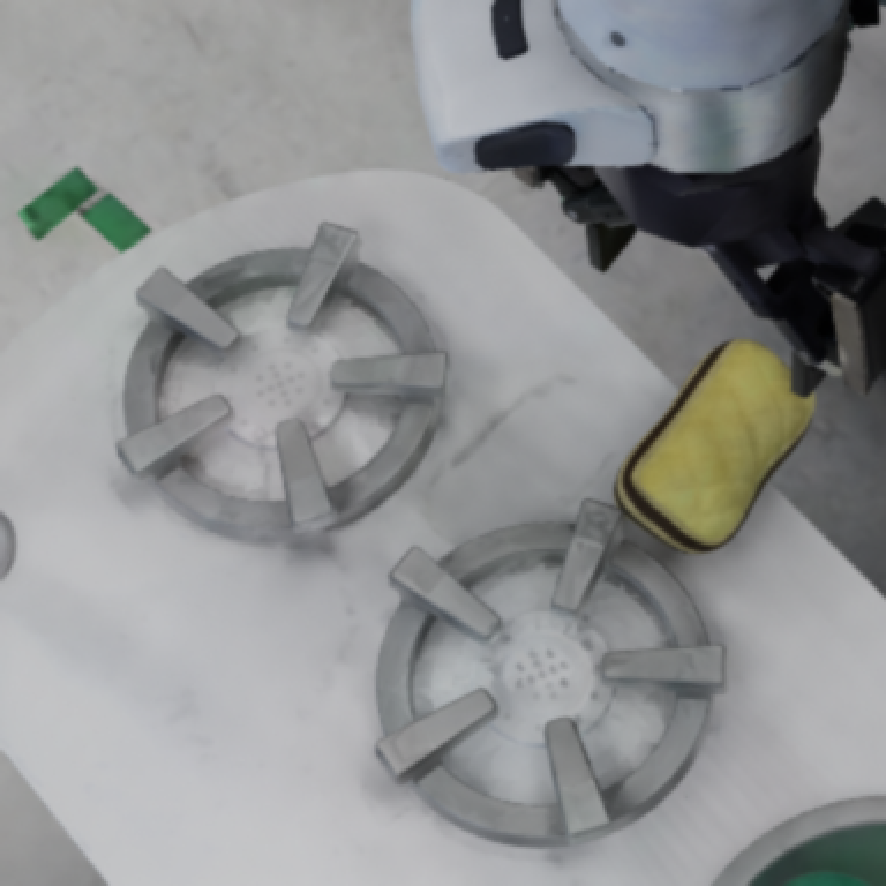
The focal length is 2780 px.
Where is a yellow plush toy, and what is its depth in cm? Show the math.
Location: (727, 444)
Edges: (651, 534), (782, 362)
Size in pixels = sqrt((782 - 651)^2 + (534 - 362)^2) = 216 px
Real size ≈ 8.6 cm
Depth = focal length * real size / size in pixels = 2780 * 8.6 / 216 = 110.7 cm
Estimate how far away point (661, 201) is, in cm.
87.1
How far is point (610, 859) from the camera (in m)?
1.054
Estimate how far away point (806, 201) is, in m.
0.896
